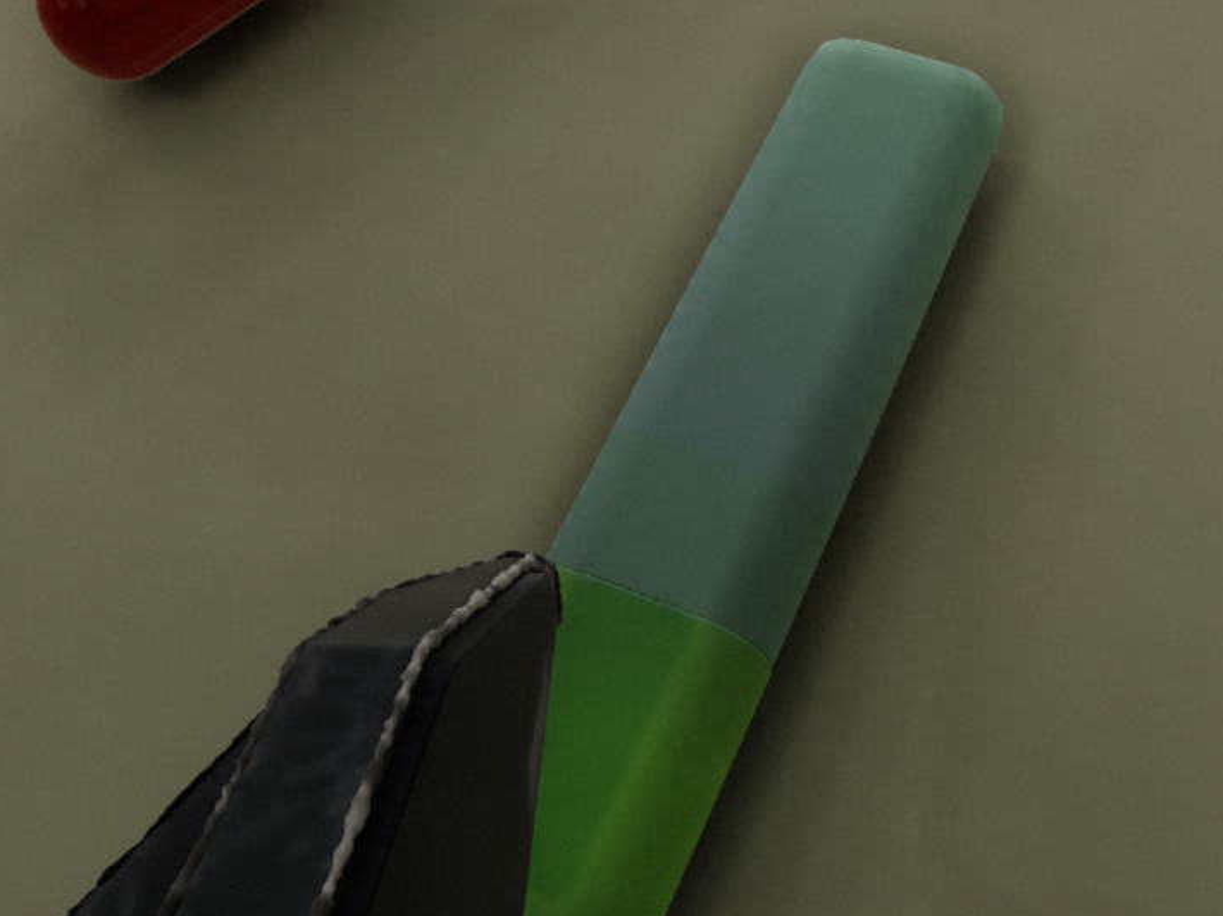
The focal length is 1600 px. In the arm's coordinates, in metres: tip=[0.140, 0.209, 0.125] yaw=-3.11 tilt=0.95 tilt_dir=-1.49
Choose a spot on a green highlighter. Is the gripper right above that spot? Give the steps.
Green highlighter: at (874, 159)
Where the gripper would land: (946, 845)
Offset right in the picture: about -0.008 m
Offset up in the picture: about 0.074 m
Picture right, in the arm's axes = (cos(yaw), sin(yaw)) = (cos(-3.11), sin(-3.11)) = (-1.000, -0.032)
Picture up, in the arm's axes = (-sin(yaw), cos(yaw)) = (0.032, -1.000)
Move = offset right * picture right + offset up * picture up = -0.008 * (-1.000, -0.032) + 0.074 * (0.032, -1.000) = (0.010, -0.074) m
New position = tip + move = (0.140, 0.209) + (0.010, -0.074) = (0.150, 0.135) m
Length of the move = sqrt(0.010^2 + (-0.074)^2) = 0.075 m
Lined up (within 0.02 m)? 0.075 >= 0.02, so no
